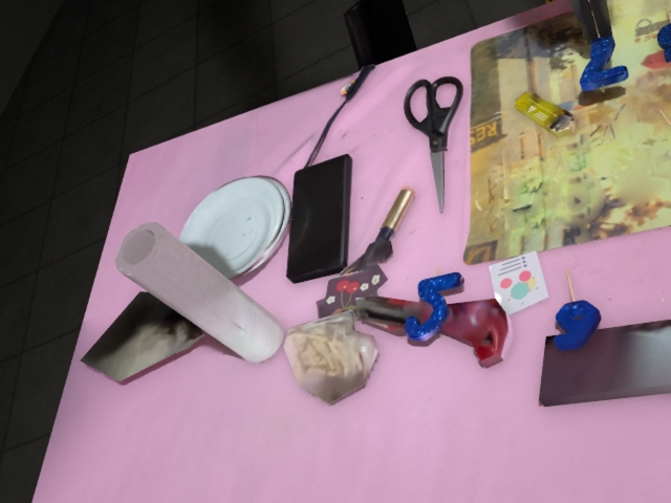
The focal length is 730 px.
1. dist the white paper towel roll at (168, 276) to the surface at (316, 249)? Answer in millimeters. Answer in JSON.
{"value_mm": 216}
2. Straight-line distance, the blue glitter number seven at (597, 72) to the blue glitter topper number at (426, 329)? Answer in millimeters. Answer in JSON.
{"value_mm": 310}
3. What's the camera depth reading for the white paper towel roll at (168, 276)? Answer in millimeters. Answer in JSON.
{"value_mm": 678}
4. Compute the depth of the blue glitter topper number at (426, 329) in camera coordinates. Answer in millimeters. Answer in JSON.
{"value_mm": 695}
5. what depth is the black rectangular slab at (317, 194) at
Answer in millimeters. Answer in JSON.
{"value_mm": 892}
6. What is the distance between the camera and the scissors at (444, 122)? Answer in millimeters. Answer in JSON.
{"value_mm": 856}
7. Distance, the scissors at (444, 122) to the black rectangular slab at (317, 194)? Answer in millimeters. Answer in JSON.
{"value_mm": 176}
